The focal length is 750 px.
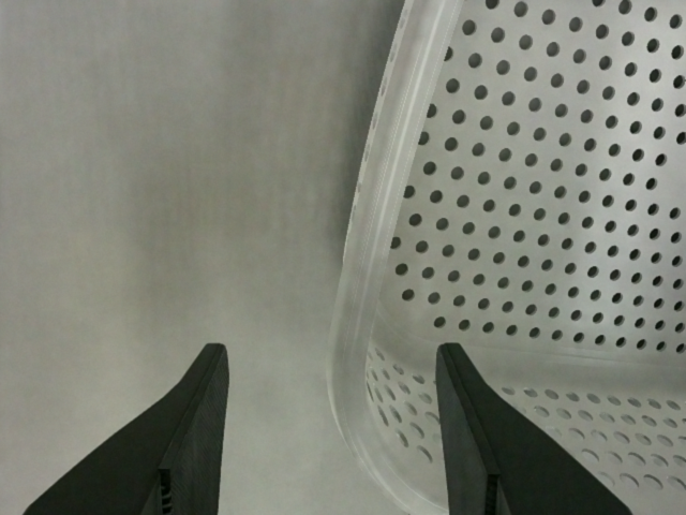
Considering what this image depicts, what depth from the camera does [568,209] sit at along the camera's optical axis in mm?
314

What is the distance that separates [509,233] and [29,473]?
0.216 metres

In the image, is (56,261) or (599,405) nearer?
(56,261)

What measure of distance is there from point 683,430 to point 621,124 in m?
0.140

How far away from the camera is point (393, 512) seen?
358 mm

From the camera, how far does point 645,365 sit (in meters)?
0.359

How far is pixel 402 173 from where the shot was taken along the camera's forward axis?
192 millimetres

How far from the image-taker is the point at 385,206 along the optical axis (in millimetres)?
194

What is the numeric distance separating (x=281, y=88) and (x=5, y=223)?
0.107 meters

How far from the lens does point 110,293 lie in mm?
278

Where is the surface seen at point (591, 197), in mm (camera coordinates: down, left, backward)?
(-25, -104, -314)

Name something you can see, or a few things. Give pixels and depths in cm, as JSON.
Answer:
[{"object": "white plastic basket", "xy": [352, 339], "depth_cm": 20.7}]

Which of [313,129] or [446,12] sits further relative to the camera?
[313,129]

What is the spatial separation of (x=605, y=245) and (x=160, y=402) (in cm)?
22.7

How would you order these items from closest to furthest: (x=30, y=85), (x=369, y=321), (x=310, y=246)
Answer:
1. (x=369, y=321)
2. (x=30, y=85)
3. (x=310, y=246)

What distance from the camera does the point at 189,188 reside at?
272 mm

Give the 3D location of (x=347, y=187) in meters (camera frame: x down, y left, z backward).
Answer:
(-0.027, -0.002, -0.289)

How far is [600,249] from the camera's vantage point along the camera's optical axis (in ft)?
1.069
